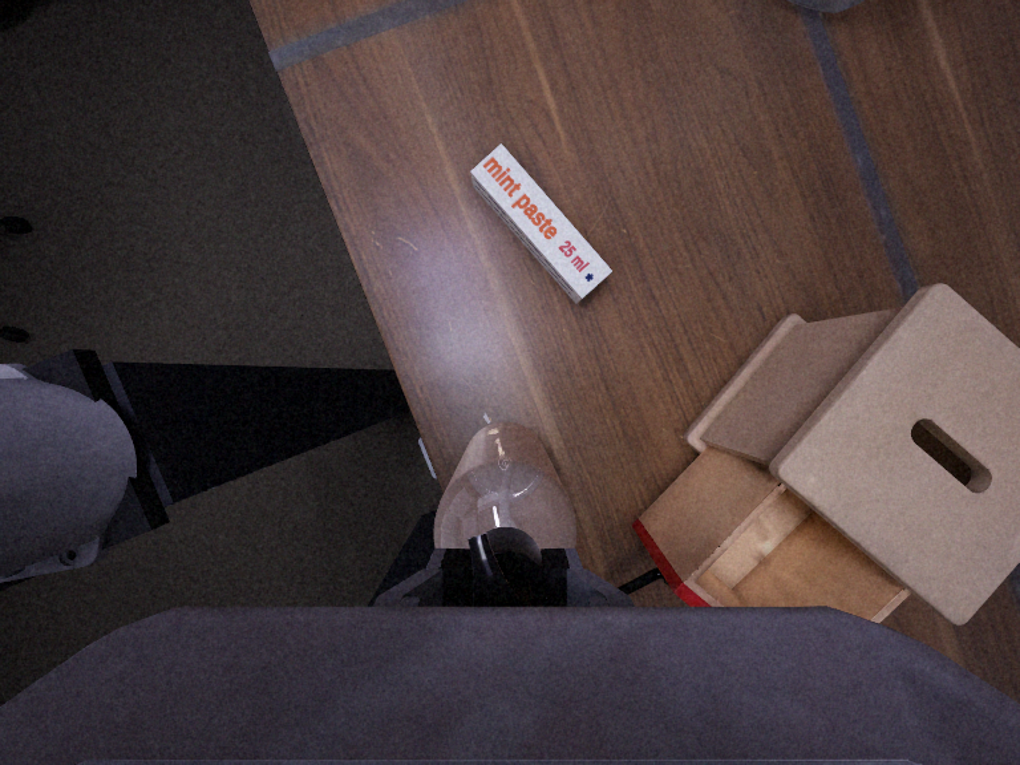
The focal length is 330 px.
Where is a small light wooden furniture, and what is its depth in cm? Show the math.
Pixel: (909, 489)
Endpoints: (832, 525), (977, 312)
Span in pixels = √((977 − 832)² + (525 − 312)²) = 258 px
Actual span ≈ 15.1 cm
Depth = focal length × actual span / span in pixels = 330 × 15.1 / 258 = 19.3 cm
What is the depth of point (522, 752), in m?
0.06
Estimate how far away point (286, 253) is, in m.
1.16
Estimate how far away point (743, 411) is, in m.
0.28
